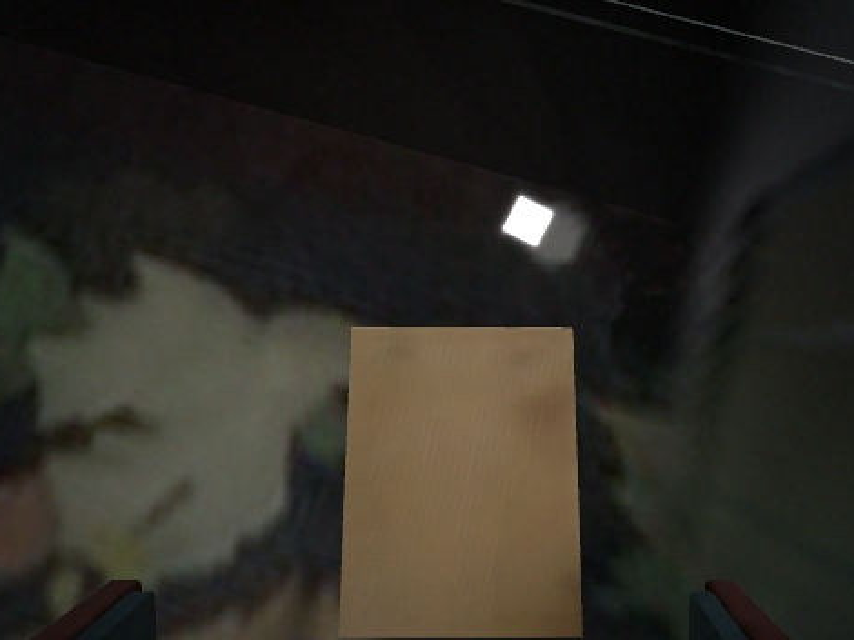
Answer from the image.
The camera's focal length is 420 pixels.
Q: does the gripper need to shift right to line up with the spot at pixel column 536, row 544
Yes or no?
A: yes
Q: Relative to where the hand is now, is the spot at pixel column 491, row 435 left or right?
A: right
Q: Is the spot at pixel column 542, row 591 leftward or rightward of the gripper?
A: right
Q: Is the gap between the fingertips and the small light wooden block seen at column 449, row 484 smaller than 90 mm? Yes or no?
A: yes
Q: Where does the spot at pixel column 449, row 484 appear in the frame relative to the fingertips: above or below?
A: above
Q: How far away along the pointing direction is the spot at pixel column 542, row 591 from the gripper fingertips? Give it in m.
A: approximately 0.03 m
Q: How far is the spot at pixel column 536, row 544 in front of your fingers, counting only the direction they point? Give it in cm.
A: approximately 3 cm
